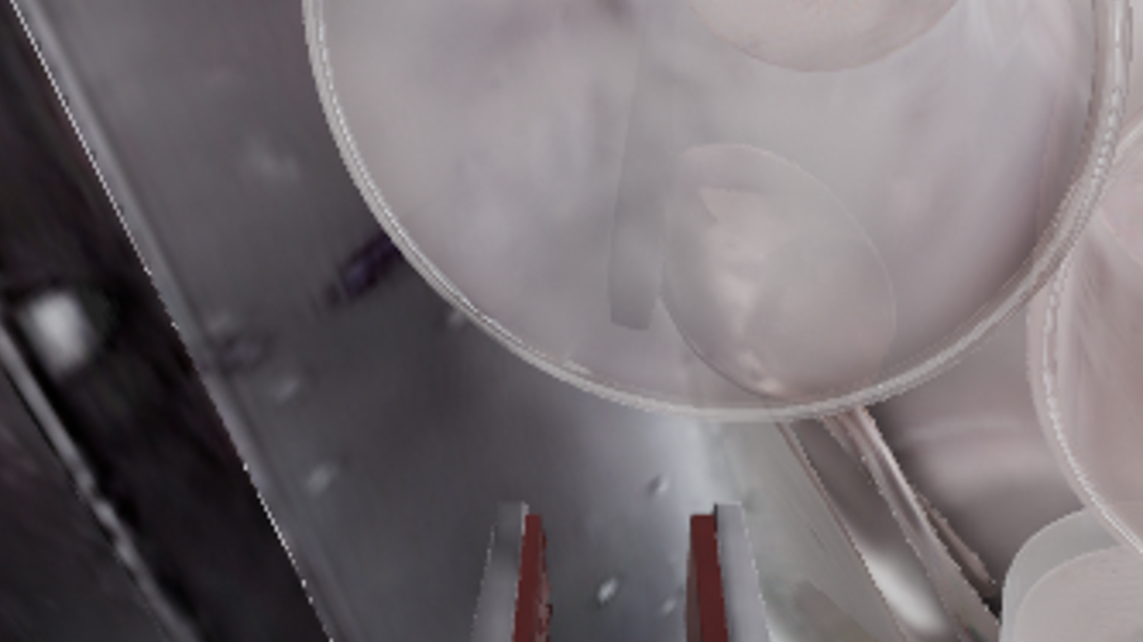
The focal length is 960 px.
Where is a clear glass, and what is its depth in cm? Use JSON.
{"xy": [633, 77], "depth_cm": 13.6}
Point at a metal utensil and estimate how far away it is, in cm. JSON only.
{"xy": [959, 609], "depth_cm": 22.0}
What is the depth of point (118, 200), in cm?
11.5
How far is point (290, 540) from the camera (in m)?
0.139
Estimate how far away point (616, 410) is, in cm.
21.5
